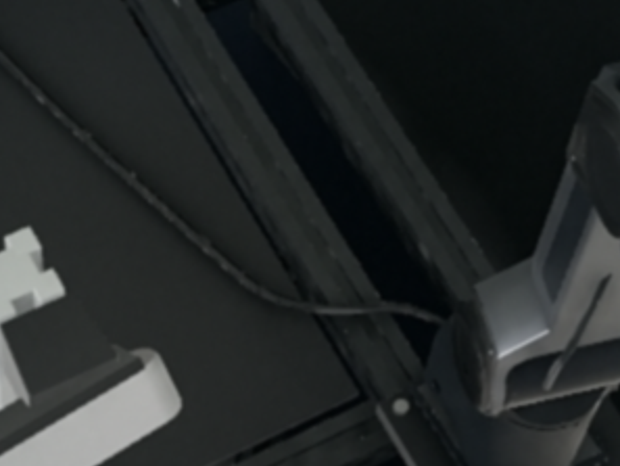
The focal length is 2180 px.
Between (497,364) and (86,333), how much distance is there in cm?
36.4

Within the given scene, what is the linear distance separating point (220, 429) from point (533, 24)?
655 mm

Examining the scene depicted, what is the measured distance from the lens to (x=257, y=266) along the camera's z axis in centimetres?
135.1

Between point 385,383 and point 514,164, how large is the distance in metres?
0.73

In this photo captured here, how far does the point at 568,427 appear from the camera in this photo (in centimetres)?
117.3

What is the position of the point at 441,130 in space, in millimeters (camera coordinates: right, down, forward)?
(125, -97, 2078)

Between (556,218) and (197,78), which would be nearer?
(556,218)

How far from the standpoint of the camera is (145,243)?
1352 mm

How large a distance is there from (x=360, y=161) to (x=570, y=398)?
0.28 metres

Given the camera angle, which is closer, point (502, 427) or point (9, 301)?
point (9, 301)

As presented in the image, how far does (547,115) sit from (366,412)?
0.64 meters

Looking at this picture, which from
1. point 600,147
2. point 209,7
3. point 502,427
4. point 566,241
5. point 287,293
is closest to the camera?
point 600,147

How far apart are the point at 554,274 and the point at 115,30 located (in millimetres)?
466

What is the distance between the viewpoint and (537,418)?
3.820 ft

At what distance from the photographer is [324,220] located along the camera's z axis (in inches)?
52.88

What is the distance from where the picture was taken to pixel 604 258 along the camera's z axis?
1.03 meters

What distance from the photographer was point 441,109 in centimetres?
205.5

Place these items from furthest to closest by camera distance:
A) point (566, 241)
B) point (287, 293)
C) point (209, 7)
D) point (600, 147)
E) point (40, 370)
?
point (209, 7) > point (287, 293) > point (566, 241) > point (600, 147) > point (40, 370)

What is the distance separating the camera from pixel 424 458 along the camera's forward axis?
125.7 centimetres

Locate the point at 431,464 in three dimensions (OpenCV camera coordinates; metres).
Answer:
(0.070, 0.134, 1.255)

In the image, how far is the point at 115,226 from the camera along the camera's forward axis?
4.450ft

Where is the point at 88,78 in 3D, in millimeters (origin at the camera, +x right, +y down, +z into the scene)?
(-143, -100, 1407)
